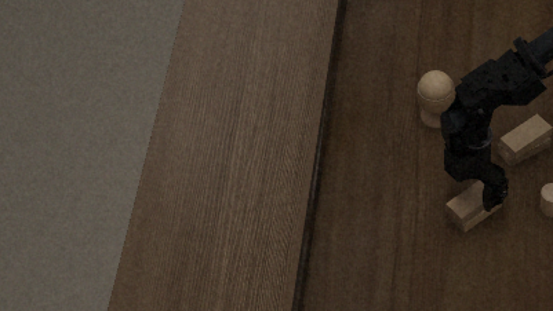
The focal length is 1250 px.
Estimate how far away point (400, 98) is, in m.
1.646
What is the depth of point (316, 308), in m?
1.476
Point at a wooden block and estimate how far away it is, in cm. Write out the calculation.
Location: (519, 139)
Endpoints: (506, 149), (547, 122)
Span in the image = √((547 - 506)² + (149 - 122)²) = 49 px
Real span ≈ 6.3 cm
Depth = focal length · real span / span in the image = 1250 · 6.3 / 49 = 160.7 cm
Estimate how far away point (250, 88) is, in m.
1.512
